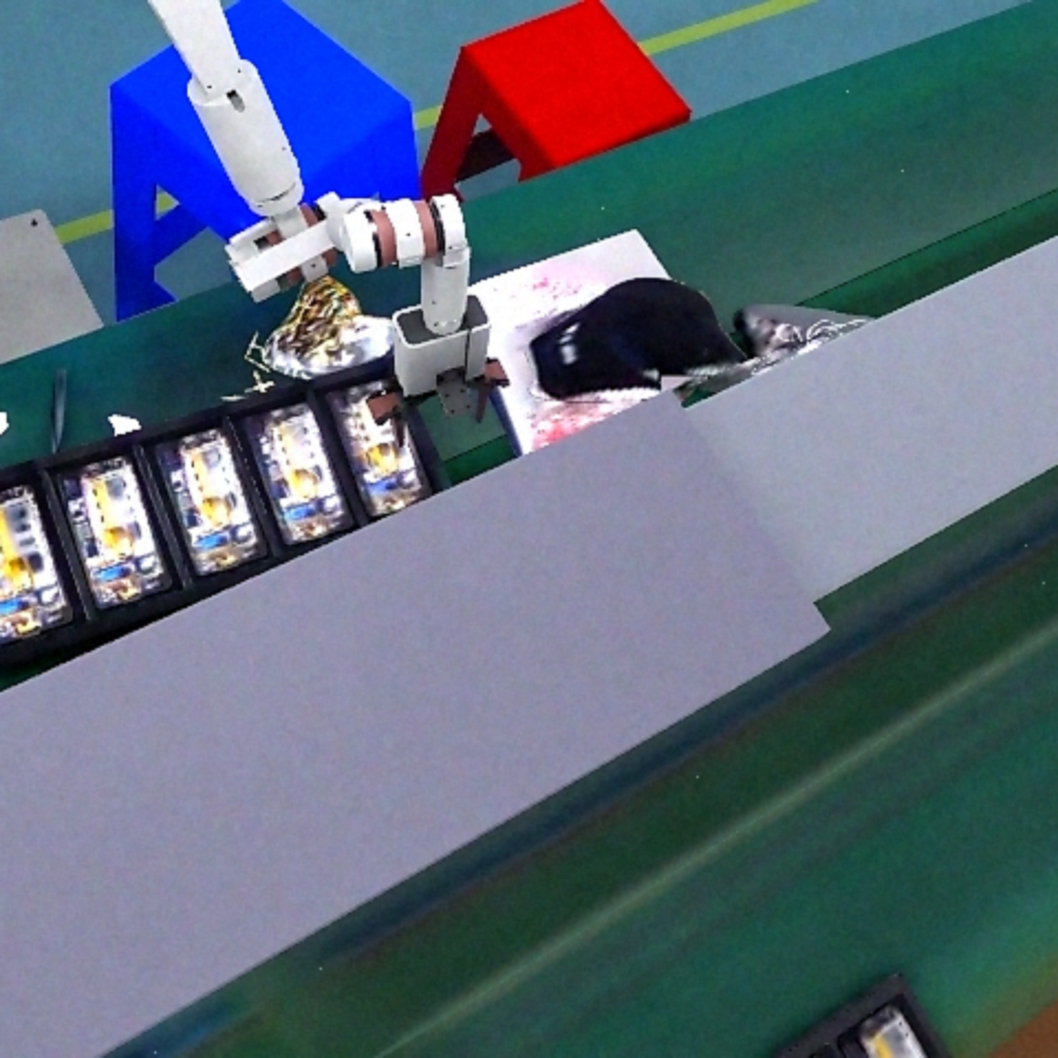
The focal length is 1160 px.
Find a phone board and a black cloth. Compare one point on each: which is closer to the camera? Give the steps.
Phone board: at (201, 497), depth ≈ 121.8 cm
Black cloth: at (609, 340), depth ≈ 140.2 cm
Compare the depths: 121.8 < 140.2
Closer to the camera: phone board
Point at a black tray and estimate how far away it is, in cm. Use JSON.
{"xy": [62, 534], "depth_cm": 116.0}
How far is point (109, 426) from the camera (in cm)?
127.0
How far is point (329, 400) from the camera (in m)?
1.288
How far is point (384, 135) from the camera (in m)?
1.622
